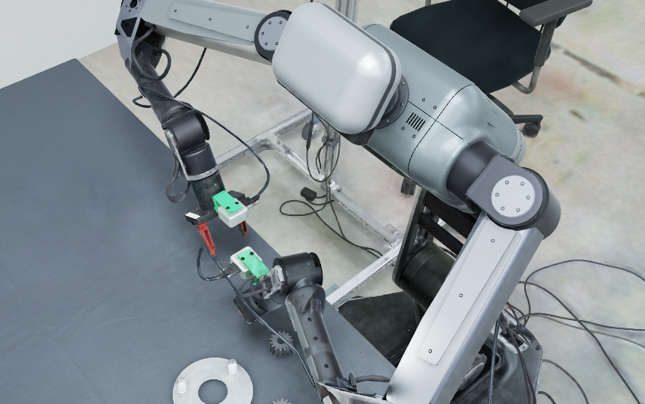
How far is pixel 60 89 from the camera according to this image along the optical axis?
2.001 meters

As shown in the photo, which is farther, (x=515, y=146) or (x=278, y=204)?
(x=278, y=204)

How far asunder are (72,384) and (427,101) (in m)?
0.781

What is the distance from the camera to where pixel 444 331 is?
1.146 meters

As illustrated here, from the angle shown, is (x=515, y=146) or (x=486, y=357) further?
(x=486, y=357)

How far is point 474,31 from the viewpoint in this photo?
283.0cm

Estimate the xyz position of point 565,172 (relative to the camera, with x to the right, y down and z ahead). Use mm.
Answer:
(907, -109, 3185)

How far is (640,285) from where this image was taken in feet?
9.267

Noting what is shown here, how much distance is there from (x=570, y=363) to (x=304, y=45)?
182.3 cm

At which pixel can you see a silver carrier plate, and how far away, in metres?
(187, 397), 1.440 metres

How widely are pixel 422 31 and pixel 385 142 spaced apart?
1.673 m

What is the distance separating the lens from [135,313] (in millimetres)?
1564

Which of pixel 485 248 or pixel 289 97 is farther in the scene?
pixel 289 97

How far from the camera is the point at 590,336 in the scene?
2.675 meters

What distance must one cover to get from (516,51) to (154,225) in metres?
1.529

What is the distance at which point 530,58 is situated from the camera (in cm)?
275.2

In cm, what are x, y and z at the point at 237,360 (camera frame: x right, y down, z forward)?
(-15.1, 28.2, 150.4)

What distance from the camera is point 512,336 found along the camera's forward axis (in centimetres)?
196.8
